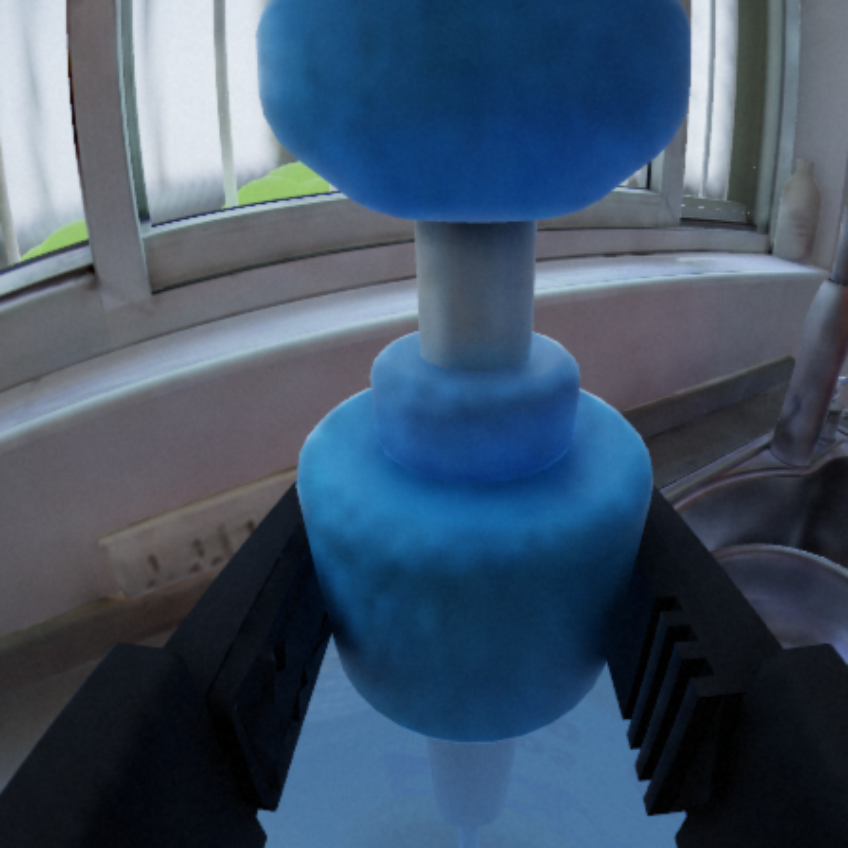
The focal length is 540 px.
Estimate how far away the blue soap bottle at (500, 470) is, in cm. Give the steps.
Actual size ~ 3.2 cm
Edges: (297, 472), (652, 469)
Apparent size = sqrt((652 - 297)**2 + (472 - 469)**2) = 355 px
Depth = focal length * actual size / apparent size = 540 * 3.2 / 355 = 4.9 cm
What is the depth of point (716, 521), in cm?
53.8
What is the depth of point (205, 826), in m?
0.031
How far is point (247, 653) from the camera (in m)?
0.039
